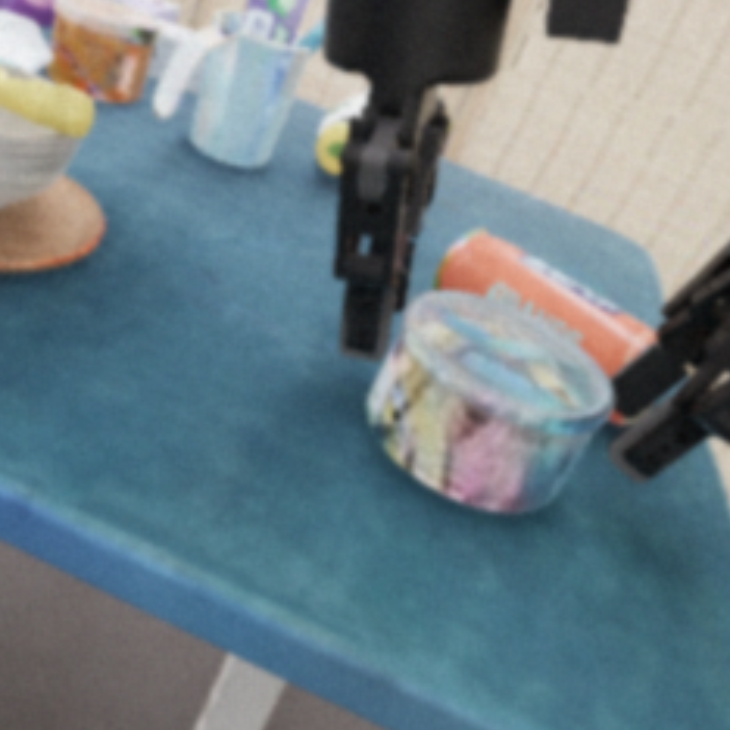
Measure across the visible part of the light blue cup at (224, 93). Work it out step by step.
Actual size ~ 9.5 cm
Edge pixels: (202, 149), (249, 34)
Size in the image = sqrt((249 - 202)**2 + (149 - 34)**2) = 124 px
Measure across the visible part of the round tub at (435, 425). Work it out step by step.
Actual size ~ 9.7 cm
Edge pixels: (373, 387), (558, 486)
Size in the image = sqrt((558 - 373)**2 + (486 - 387)**2) = 210 px
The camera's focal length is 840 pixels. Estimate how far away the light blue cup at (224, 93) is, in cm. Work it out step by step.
Depth = focal length * actual size / size in the image = 840 * 9.5 / 124 = 64.4 cm
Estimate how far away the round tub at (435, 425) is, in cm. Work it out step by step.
Depth = focal length * actual size / size in the image = 840 * 9.7 / 210 = 38.8 cm
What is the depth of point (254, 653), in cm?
30.1
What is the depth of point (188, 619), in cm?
30.2
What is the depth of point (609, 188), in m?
1.242
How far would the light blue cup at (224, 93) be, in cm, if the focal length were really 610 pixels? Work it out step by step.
Depth = focal length * actual size / size in the image = 610 * 9.5 / 124 = 46.7 cm
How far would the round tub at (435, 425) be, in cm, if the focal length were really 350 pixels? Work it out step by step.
Depth = focal length * actual size / size in the image = 350 * 9.7 / 210 = 16.2 cm
